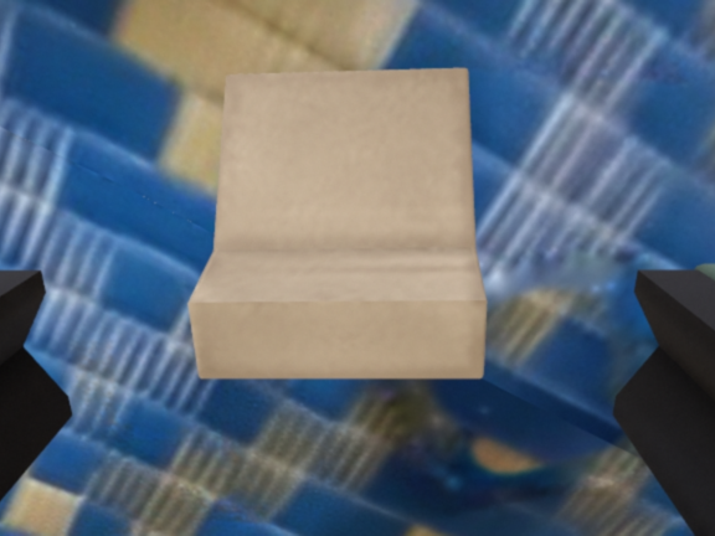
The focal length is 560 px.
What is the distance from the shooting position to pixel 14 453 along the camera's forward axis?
6.6 cm

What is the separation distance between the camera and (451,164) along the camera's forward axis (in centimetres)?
10.4

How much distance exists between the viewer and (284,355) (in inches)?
3.67

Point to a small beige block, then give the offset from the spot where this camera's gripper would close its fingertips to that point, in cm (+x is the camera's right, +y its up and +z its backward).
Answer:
(314, 287), offset (-0.5, 0.3, -0.7)

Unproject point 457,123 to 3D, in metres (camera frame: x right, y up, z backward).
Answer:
(0.019, 0.027, -0.106)

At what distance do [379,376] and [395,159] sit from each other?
40mm

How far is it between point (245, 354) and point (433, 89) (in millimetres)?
61

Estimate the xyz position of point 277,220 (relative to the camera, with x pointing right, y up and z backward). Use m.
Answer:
(-0.015, 0.009, -0.104)

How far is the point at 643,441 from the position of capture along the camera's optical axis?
6.8 centimetres

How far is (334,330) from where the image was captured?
3.58 inches

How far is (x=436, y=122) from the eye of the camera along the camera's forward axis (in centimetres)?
10.7

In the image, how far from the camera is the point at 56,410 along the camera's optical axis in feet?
0.24

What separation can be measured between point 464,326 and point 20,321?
0.201 feet

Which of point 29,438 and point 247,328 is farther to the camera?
point 247,328

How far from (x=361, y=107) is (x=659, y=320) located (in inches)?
2.62

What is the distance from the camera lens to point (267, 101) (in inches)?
4.35

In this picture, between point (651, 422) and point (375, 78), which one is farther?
point (375, 78)
